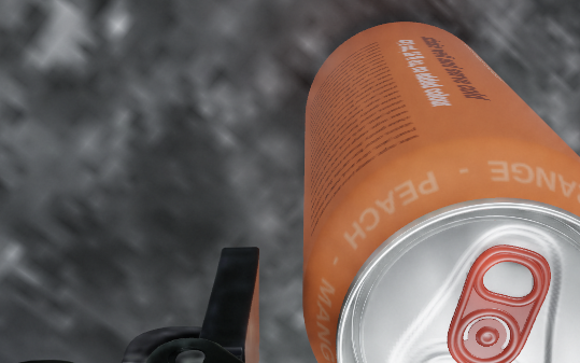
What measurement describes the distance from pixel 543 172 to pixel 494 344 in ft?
0.104

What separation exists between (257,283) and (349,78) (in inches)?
3.48

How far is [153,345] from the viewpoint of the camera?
0.411 ft

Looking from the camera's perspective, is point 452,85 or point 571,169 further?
point 452,85

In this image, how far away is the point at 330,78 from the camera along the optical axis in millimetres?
241

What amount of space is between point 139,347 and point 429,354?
53 mm

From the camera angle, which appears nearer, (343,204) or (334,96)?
(343,204)

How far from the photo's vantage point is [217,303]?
0.132m

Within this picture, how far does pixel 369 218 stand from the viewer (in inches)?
5.57

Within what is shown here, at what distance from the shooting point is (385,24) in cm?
26.5

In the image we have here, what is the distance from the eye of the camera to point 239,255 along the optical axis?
14.9 cm

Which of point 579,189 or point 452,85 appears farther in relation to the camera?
point 452,85

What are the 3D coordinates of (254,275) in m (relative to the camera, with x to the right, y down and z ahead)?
(-0.006, 0.016, 0.142)

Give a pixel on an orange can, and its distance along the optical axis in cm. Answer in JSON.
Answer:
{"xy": [494, 225], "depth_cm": 13.6}

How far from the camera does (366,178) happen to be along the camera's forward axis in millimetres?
147

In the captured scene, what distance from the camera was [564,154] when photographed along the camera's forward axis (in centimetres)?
14.4

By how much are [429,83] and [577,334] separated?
68 millimetres

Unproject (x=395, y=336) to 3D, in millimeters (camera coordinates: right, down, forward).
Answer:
(19, 28, 143)
